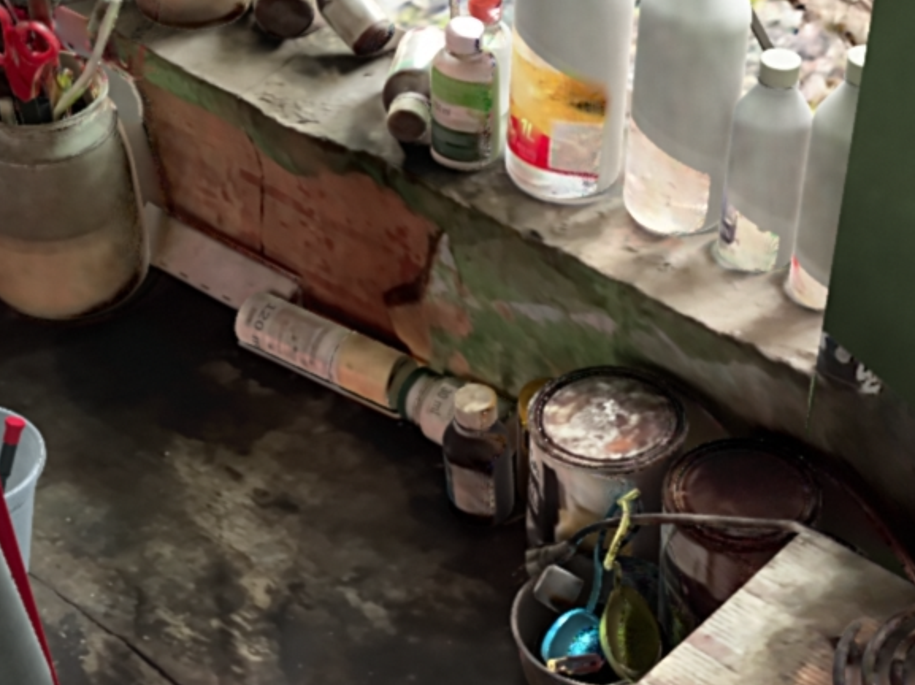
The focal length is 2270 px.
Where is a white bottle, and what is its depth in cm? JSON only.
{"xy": [592, 46], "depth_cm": 159.5}
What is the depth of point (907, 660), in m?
1.406
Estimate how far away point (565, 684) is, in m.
1.511
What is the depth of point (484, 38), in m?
1.710
